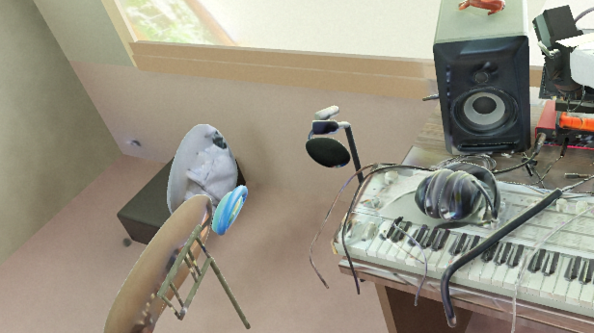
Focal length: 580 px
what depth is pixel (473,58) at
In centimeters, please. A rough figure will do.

About 106 cm from the camera.

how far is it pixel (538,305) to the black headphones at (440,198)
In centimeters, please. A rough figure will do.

24 cm or so.

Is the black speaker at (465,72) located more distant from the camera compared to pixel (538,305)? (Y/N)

Y.

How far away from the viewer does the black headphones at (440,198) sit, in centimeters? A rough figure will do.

About 100 cm.

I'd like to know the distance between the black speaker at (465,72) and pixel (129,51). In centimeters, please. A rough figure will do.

About 174 cm, straight-line.

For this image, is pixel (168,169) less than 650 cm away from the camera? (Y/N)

Y.

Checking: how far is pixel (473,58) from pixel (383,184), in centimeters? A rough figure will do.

Roughly 30 cm in a straight line.

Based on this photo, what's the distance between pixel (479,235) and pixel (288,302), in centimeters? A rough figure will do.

Roughly 117 cm.

